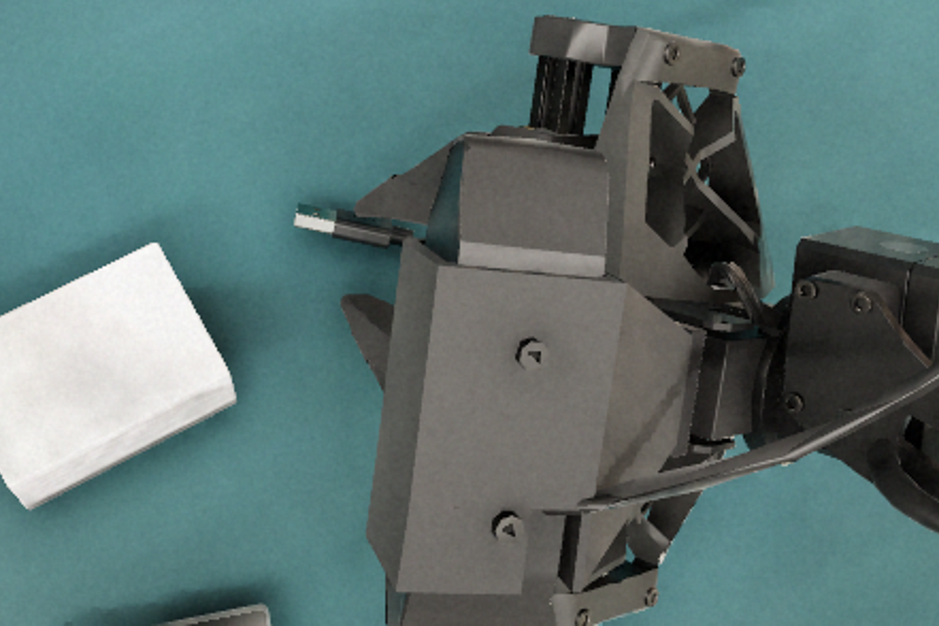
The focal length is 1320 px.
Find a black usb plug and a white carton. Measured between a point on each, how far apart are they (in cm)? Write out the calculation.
Black usb plug: at (350, 231), depth ≈ 40.6 cm
White carton: at (105, 369), depth ≈ 36.0 cm
Difference in the image plane ≈ 7.1 cm
Depth difference = 40.6 - 36.0 = 4.6 cm
Total distance = √(difference in the image plane² + depth difference²) = √(7.1² + 4.6²) = 8.5 cm
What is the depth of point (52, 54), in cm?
43.2
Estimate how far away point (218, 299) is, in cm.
40.7
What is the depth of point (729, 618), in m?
0.39
